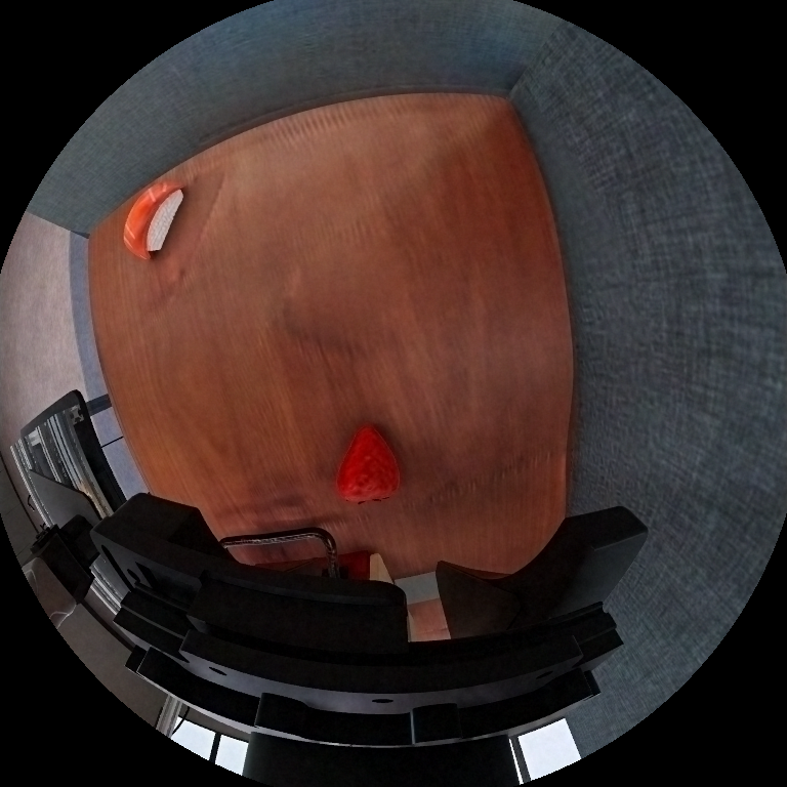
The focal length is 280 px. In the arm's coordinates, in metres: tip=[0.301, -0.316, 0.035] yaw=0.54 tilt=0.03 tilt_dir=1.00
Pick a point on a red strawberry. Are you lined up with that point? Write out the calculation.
Red strawberry: at (372, 462)
Going straight down, the gripper lands at: (377, 493)
Gap right in the image: about -0.003 m
Gap up in the image: about 0.045 m
Image right, in the arm's axes = (cos(yaw), sin(yaw)) = (cos(0.54), sin(0.54)) = (0.858, 0.514)
Image up, in the arm's axes = (-sin(yaw), cos(yaw)) = (-0.514, 0.858)
Move = gap right * image right + gap up * image up = -0.003 * (0.858, 0.514) + 0.045 * (-0.514, 0.858) = (-0.026, 0.037) m
New position = tip + move = (0.301, -0.316) + (-0.026, 0.037) = (0.275, -0.279) m
Distance to move = sqrt((-0.026)^2 + 0.037^2) = 0.045 m
Lined up (within 0.02 m)? 0.045 >= 0.02, so no
